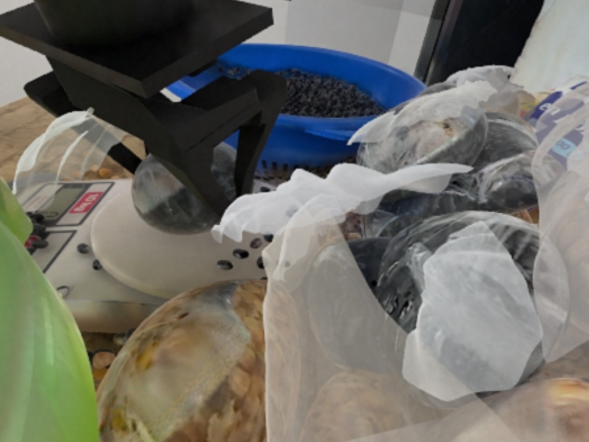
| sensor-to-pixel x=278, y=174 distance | 345 millimetres |
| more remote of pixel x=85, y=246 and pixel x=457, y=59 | Pixel x=457, y=59 |
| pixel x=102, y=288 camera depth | 213 millimetres |
